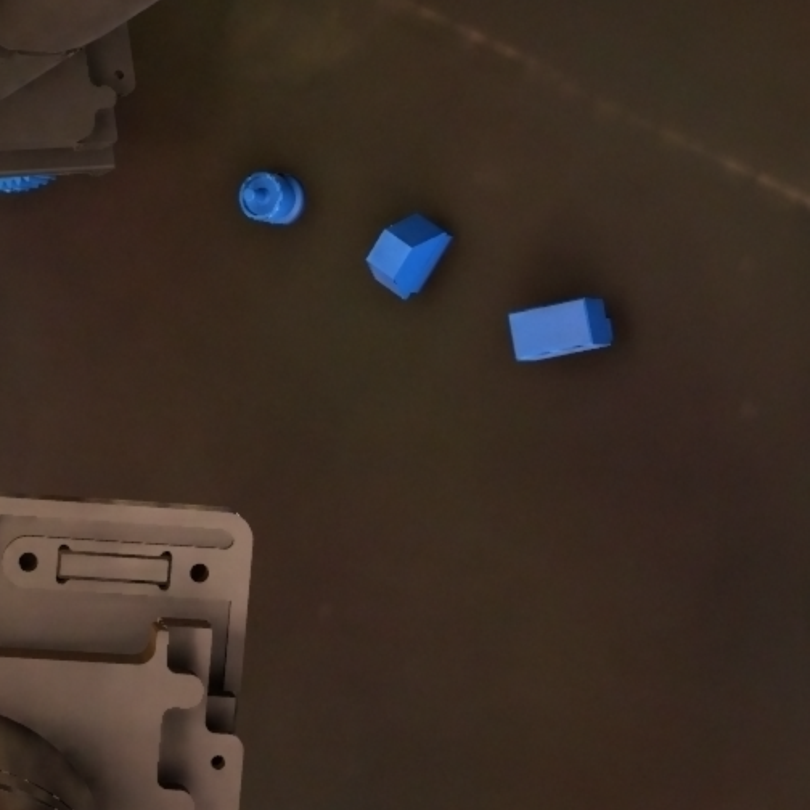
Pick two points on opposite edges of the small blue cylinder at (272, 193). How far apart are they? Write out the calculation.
Physical span ≈ 1.4 cm
Edge pixels: (271, 223), (274, 173)
Apparent span = √((274 − 271)² + (223 − 173)²) = 50 px
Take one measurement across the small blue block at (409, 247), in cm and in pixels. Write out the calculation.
Physical span ≈ 2.1 cm
Edge pixels: (385, 287), (427, 219)
Apparent span = √((427 − 385)² + (287 − 219)²) = 80 px
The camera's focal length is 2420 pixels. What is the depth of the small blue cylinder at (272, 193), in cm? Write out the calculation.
Distance from the camera = focal length × physical span / apparent span = 2420 × 1.4 / 50 = 67.8 cm
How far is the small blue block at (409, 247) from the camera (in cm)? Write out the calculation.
Distance from the camera = focal length × physical span / apparent span = 2420 × 2.1 / 80 = 63.5 cm
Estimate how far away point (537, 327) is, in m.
0.613
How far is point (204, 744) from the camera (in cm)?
41.4
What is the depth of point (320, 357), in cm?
66.9
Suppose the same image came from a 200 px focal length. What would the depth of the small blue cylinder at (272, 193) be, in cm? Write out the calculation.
Distance from the camera = focal length × physical span / apparent span = 200 × 1.4 / 50 = 5.6 cm
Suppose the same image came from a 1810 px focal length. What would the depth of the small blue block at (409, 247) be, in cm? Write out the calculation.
Distance from the camera = focal length × physical span / apparent span = 1810 × 2.1 / 80 = 47.5 cm
